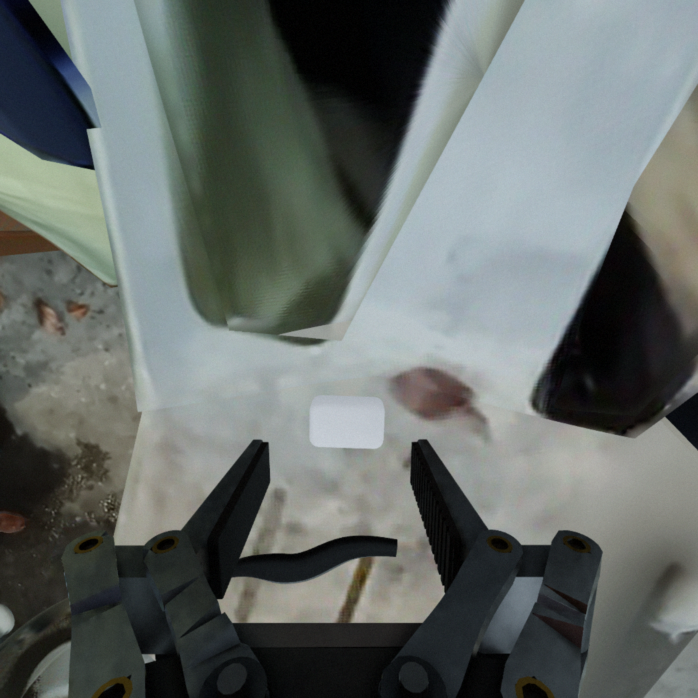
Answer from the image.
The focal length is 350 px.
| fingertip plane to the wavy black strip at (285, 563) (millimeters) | 29 |
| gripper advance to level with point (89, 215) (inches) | 10.1 |
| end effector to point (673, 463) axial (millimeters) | 30 |
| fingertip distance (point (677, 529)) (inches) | 8.4 |
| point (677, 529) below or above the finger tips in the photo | below |
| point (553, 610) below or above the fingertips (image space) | below |
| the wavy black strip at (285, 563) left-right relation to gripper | left |
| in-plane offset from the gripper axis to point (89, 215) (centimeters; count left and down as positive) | (+28.8, -15.9) |
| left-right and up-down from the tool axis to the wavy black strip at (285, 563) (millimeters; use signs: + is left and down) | (+34, +87) |
